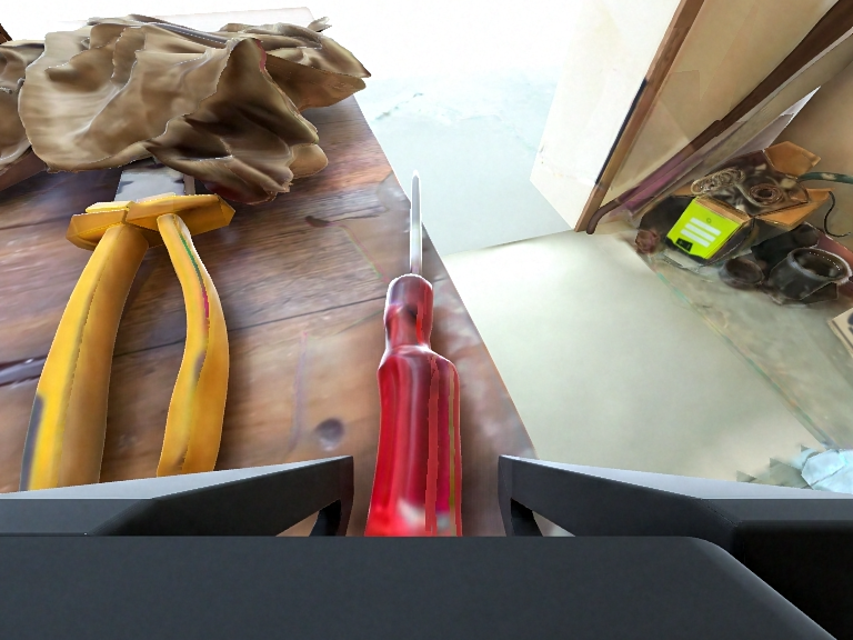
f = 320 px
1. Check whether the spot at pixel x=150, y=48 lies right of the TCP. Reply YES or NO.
NO
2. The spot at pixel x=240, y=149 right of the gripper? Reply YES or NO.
NO
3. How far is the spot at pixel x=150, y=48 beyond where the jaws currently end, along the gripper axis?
8.7cm
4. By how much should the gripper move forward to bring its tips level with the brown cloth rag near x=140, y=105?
7.8cm
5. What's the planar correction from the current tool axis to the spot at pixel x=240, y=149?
9.4cm left, then 13.4cm up
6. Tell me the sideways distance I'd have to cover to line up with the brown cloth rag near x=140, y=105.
15.4cm left
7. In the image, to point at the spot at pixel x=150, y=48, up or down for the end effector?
Up
